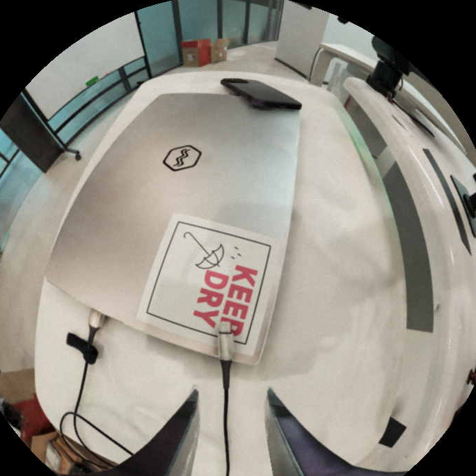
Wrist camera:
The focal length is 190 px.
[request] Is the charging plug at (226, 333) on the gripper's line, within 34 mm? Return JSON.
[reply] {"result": true}
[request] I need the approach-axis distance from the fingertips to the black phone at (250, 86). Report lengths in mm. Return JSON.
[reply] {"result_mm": 197}
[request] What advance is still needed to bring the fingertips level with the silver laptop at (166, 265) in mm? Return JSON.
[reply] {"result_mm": 65}
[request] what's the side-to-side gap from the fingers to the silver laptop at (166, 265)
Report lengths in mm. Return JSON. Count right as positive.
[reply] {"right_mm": -48}
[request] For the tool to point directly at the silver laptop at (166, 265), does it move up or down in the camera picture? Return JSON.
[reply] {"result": "up"}
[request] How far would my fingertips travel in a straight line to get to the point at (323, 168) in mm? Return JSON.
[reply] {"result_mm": 249}
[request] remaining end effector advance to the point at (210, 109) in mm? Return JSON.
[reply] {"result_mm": 159}
